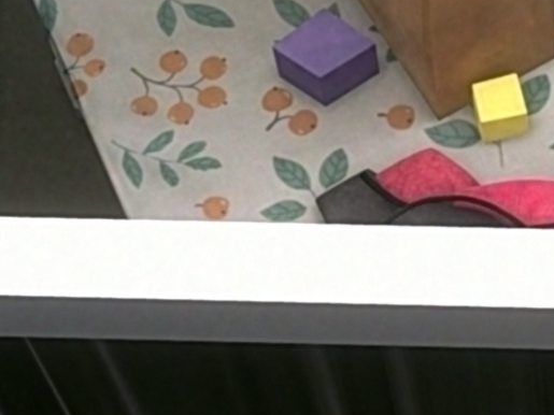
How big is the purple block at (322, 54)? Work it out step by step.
Physical size ≈ 6.7 cm
Opposite edges: (300, 24), (350, 91)
Apparent size = √((350 − 300)² + (91 − 24)²) = 84 px
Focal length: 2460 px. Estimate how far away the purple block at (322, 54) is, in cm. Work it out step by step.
Depth = focal length × physical size / apparent size = 2460 × 6.7 / 84 = 196.2 cm
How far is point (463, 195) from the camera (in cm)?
183.6
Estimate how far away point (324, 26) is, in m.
1.886
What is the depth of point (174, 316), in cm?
70.8
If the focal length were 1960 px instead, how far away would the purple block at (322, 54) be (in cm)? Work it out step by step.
Depth = focal length × physical size / apparent size = 1960 × 6.7 / 84 = 156.3 cm
